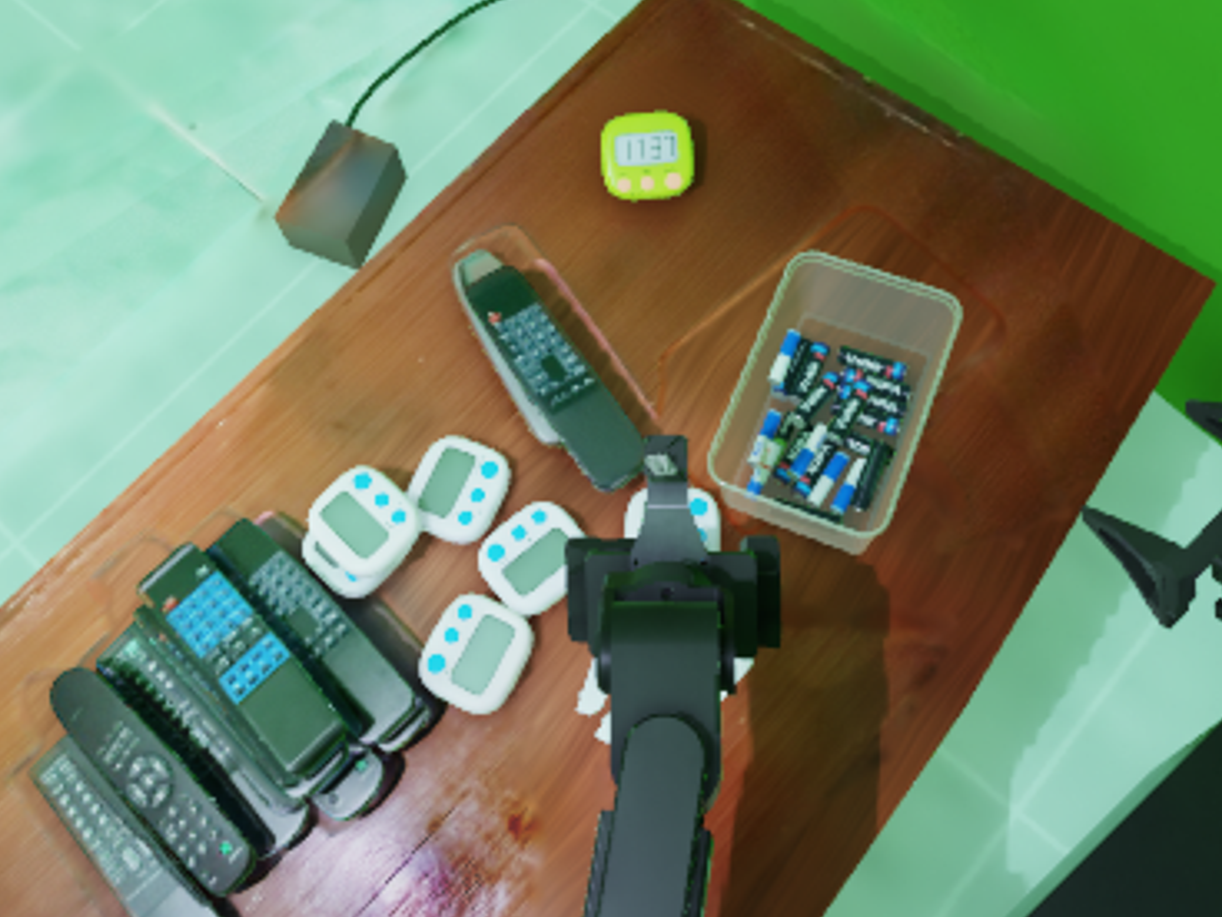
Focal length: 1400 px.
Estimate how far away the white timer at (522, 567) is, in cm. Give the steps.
True span ≈ 7.3 cm
Endpoints: (496, 594), (570, 520)
Span in pixels = √((570 - 496)² + (594 - 520)²) = 105 px
Distance from the camera = focal length · true span / span in pixels = 1400 · 7.3 / 105 = 97.3 cm
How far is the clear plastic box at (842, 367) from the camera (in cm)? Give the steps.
True span ≈ 19.9 cm
Endpoints: (784, 527), (878, 269)
Span in pixels = √((878 - 784)² + (527 - 269)²) = 275 px
Distance from the camera = focal length · true span / span in pixels = 1400 · 19.9 / 275 = 101.3 cm
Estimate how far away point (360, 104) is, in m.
1.620
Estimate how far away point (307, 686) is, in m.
0.922
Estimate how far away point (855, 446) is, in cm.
100.8
